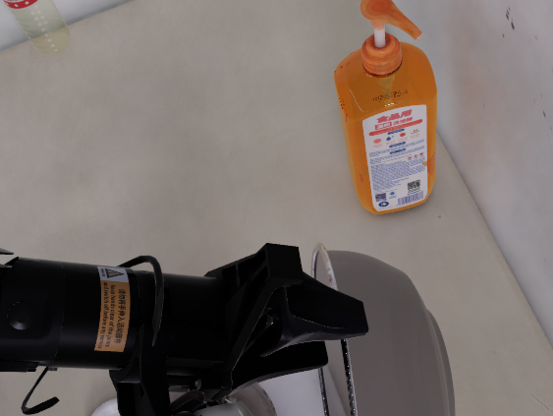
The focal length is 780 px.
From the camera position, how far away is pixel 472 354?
79.5cm

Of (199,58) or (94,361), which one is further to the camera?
(199,58)

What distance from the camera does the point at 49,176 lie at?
3.288ft

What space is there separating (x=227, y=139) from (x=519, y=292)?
396 millimetres

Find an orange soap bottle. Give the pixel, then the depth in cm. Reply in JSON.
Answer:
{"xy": [391, 172], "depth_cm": 81.9}

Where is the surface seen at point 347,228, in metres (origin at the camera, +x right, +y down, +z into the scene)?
(0.080, 0.024, 0.892)

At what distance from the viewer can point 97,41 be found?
110.5cm

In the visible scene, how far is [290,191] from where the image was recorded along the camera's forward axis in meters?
0.93

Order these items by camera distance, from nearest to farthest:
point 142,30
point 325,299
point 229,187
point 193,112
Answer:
point 325,299 < point 229,187 < point 193,112 < point 142,30

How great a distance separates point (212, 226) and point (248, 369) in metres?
0.46

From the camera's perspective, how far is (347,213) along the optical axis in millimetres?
901

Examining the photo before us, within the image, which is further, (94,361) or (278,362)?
(278,362)

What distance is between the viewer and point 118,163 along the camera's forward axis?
0.99 metres

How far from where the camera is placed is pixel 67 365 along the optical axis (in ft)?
1.33

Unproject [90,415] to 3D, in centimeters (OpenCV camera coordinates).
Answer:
(-19.9, 22.2, 83.2)

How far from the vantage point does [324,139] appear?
0.96m

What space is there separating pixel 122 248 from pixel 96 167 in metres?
0.13

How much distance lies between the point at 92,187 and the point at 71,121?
0.376ft
